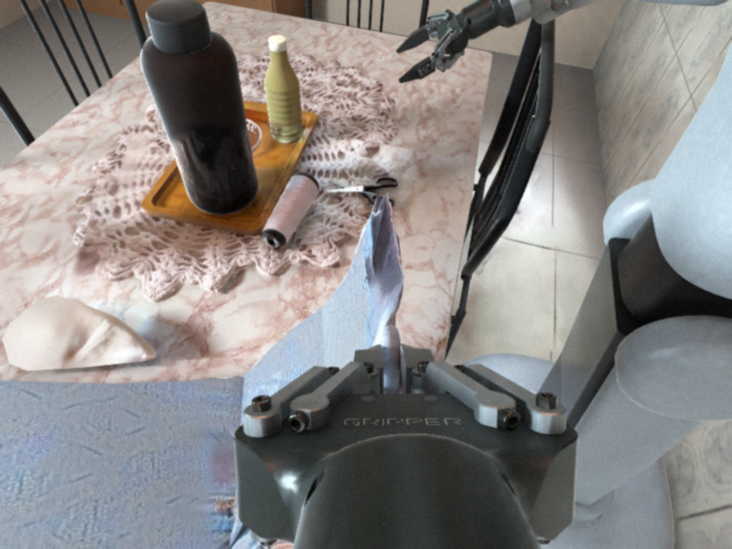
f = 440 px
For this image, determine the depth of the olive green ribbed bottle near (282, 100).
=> about 74.7 cm
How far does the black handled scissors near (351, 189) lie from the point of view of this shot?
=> about 75.9 cm
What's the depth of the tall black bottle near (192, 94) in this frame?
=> about 52.8 cm
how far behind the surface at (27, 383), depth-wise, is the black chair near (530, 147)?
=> about 12.1 cm
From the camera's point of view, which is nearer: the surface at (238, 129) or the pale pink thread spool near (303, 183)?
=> the surface at (238, 129)
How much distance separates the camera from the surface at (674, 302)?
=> about 45.1 cm
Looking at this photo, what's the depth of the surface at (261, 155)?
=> about 79.9 cm
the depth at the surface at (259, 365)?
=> about 51.6 cm
